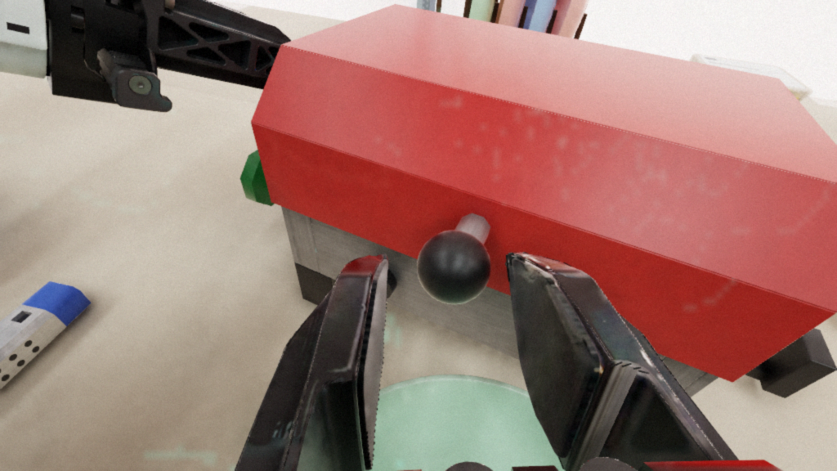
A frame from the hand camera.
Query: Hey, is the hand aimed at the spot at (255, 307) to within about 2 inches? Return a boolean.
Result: false
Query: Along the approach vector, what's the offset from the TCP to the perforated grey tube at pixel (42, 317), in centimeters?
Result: Still 5.4 centimeters.
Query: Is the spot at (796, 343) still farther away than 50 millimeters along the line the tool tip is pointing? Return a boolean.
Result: false
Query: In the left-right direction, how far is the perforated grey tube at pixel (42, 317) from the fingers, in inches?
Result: Maybe 7.8 inches left.
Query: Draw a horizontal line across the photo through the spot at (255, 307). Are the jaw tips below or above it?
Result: In the photo, the jaw tips are above the spot at (255, 307).
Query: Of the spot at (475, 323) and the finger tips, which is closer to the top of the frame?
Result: The finger tips are closer to the top edge than the spot at (475, 323).
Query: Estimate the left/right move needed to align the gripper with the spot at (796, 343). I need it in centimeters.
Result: Best guess: 17.8 centimeters right.
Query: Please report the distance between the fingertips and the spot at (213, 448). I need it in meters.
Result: 0.145 meters from the fingertips.
